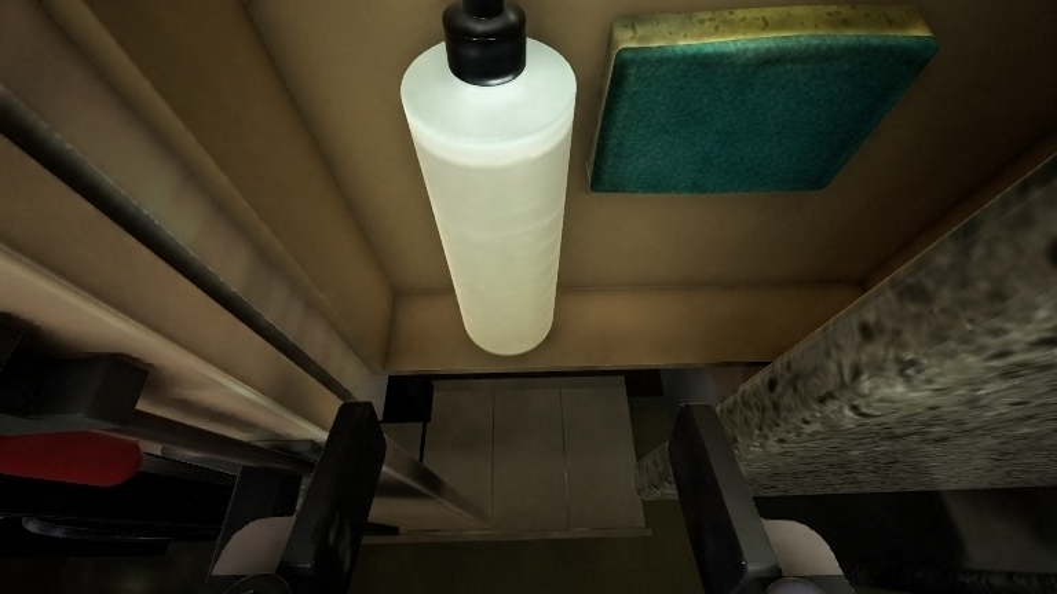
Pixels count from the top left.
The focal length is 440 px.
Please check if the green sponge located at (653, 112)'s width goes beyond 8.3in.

Nope

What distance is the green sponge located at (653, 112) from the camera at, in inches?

I'd say 7.0in.

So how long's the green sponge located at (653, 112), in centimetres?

12.3cm or so.

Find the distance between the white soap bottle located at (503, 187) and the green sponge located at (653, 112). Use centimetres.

About 7.4cm apart.

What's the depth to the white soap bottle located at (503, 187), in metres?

The white soap bottle located at (503, 187) sits about 0.156m away.

